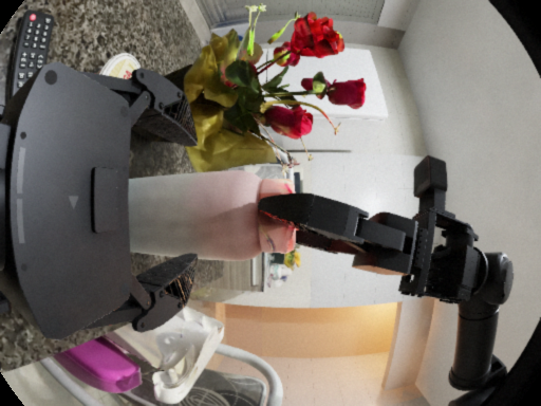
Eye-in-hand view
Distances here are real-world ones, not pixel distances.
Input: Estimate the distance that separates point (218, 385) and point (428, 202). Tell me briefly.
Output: Estimated: 47.2 cm.
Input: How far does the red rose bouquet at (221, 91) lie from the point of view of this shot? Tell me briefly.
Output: It's 25.6 cm away.
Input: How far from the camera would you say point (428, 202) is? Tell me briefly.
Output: Depth: 22.1 cm.
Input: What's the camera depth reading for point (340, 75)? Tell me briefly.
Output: Around 138.0 cm.
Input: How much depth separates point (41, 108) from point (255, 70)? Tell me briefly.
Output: Point (255, 70) is farther by 22.5 cm.
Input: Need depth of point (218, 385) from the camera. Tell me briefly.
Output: Somewhere near 31.6 cm.
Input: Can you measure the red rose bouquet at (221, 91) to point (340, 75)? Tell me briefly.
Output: Somewhere around 149.5 cm.
